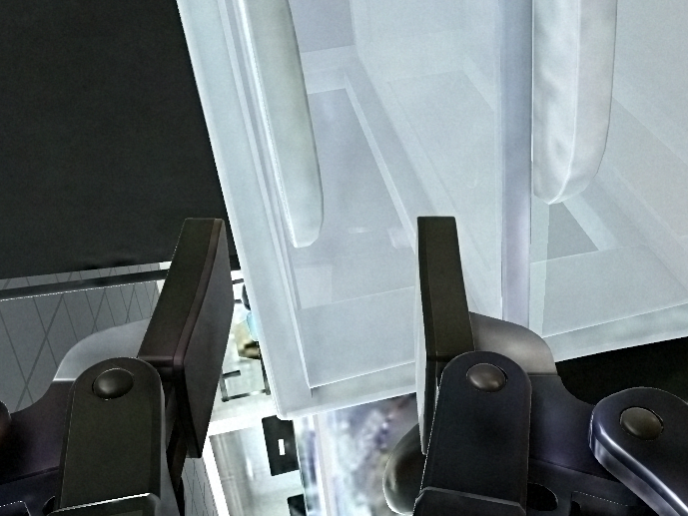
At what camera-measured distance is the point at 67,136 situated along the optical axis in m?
1.237

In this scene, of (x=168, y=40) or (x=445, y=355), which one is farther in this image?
(x=168, y=40)

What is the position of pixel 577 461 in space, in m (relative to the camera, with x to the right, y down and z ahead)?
(0.030, 0.026, 0.102)

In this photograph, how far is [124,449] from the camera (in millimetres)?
98

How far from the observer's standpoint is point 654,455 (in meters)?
0.095

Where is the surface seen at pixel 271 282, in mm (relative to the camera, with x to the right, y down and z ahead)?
(-23, 8, 253)

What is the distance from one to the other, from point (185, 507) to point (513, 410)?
5.2cm

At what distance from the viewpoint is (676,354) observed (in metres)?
1.140

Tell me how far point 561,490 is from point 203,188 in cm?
123.2

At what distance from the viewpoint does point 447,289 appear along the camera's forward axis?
12.4cm

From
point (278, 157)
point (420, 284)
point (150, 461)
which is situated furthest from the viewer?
point (278, 157)

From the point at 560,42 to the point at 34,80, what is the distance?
1136mm

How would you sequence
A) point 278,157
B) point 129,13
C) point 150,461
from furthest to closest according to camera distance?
point 129,13 → point 278,157 → point 150,461

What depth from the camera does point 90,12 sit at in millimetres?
1163

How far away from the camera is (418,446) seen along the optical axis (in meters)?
1.201

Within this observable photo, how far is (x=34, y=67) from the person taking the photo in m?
1.184

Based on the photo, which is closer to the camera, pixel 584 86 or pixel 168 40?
pixel 584 86

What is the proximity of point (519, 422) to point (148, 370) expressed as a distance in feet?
0.163

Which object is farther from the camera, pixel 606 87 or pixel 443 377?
pixel 606 87

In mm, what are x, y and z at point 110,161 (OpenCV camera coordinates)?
(-370, -154, 1261)

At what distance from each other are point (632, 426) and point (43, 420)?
7.7 centimetres

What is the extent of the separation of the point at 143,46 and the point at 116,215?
281mm

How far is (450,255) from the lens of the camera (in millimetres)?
132
